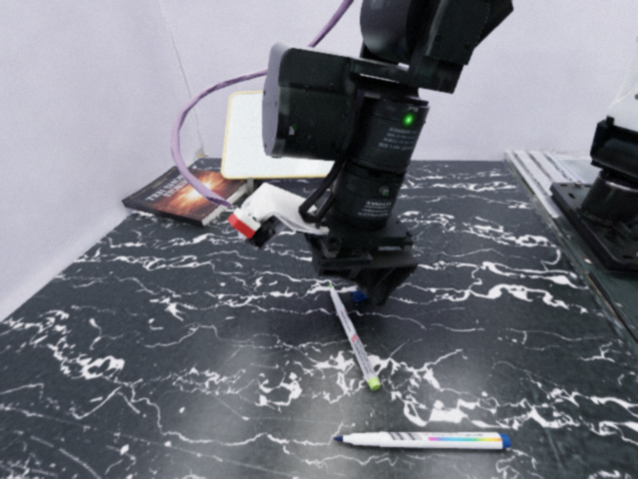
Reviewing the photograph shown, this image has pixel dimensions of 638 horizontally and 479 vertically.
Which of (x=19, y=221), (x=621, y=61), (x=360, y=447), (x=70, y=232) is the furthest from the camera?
(x=621, y=61)

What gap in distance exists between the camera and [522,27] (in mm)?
543

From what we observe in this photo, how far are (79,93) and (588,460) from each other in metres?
0.765

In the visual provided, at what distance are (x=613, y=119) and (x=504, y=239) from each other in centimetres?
17.7

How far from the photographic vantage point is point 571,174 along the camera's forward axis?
567 mm

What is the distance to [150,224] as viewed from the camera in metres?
0.522

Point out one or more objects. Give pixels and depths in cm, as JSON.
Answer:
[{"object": "white pen", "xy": [478, 439], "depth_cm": 22.7}]

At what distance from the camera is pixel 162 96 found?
661 mm

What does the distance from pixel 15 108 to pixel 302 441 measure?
547mm

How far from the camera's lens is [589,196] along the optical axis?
40.7 cm

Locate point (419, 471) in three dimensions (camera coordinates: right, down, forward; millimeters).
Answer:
(76, 176, 222)

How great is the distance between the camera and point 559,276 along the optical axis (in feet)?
1.192

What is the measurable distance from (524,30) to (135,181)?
80.7 cm

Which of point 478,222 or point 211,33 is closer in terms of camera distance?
point 478,222

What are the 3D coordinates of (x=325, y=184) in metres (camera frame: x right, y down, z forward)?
(0.005, -0.044, 0.235)

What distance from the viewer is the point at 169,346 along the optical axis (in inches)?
12.68

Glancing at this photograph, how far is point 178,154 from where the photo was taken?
0.757 feet

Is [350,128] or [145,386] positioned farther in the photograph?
[145,386]
